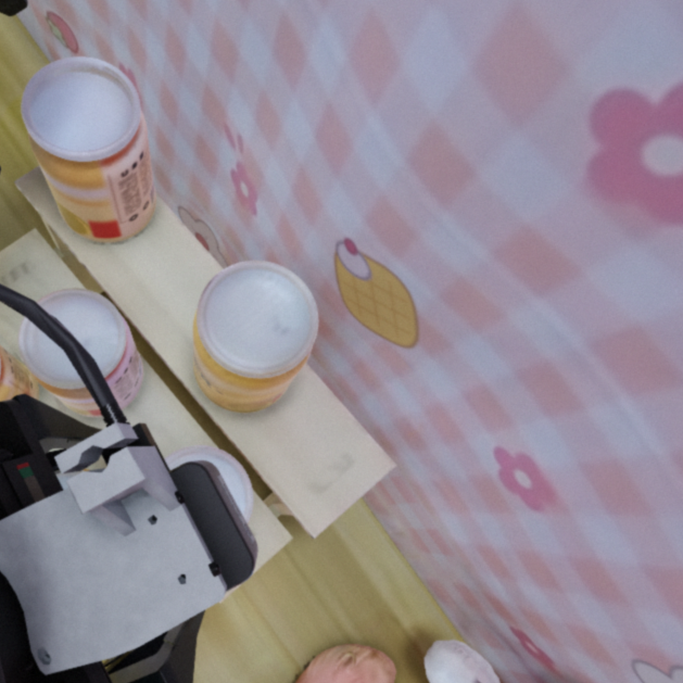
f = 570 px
> depth from camera for the orange jar at <90, 111>
The depth of the orange jar at <90, 111> is 28.6 centimetres.
> Measure how far the surface at <83, 388> and the orange jar at <90, 111> are from each other.
The distance from the surface at <83, 388> to the orange jar at <90, 111> is 15.0 centimetres.
> Okay, the surface at <83, 388> versus the surface at <79, 536>: which one's closer to the camera?
Of the surface at <83, 388> and the surface at <79, 536>, the one in front from the camera's view is the surface at <79, 536>.
> How far away does the surface at <119, 109> sit from the point where this was shot?
Looking through the camera, the surface at <119, 109> is about 29.1 centimetres away.
> I need to know if the surface at <115, 526> is closer than 10 centimetres to the camera. Reply YES or NO.
NO
